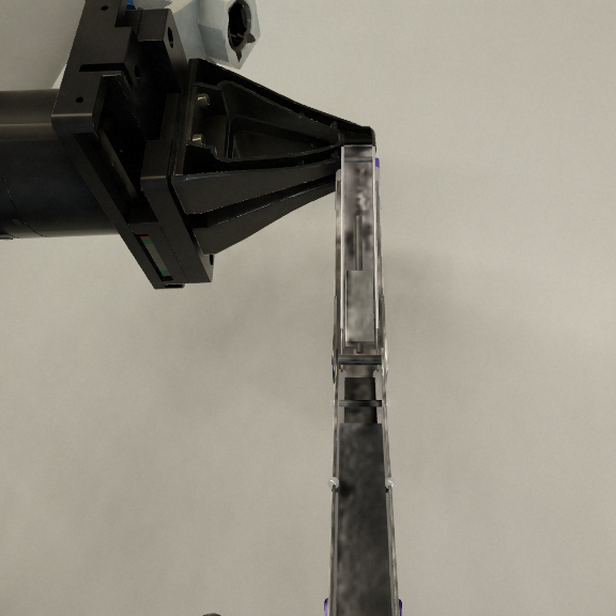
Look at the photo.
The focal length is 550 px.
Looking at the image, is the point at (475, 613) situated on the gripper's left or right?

Going by the photo, right.

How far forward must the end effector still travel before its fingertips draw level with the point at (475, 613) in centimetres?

Close to 7.9cm.

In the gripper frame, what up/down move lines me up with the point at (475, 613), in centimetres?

It's 9.1cm down in the gripper's frame.

